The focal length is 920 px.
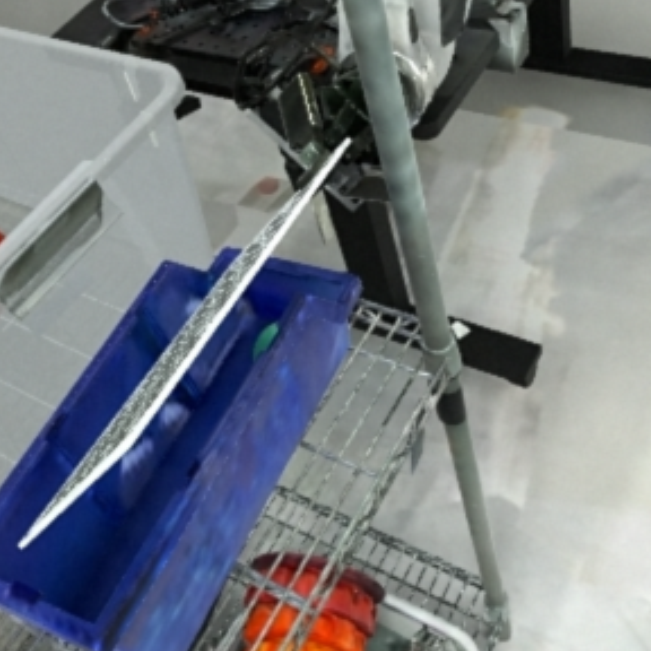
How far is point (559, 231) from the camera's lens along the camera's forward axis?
1813mm

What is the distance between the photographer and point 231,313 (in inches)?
33.98

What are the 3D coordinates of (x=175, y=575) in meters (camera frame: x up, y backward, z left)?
(-0.169, -0.652, 0.103)

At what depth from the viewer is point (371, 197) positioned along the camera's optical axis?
2.430 ft

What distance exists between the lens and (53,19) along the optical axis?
6.743ft

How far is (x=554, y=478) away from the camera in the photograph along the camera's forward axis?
1.505 meters

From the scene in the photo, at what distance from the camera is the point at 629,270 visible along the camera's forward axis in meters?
1.719

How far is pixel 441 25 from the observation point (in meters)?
0.823

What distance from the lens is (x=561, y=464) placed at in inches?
59.70

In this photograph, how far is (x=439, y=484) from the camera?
1.543m
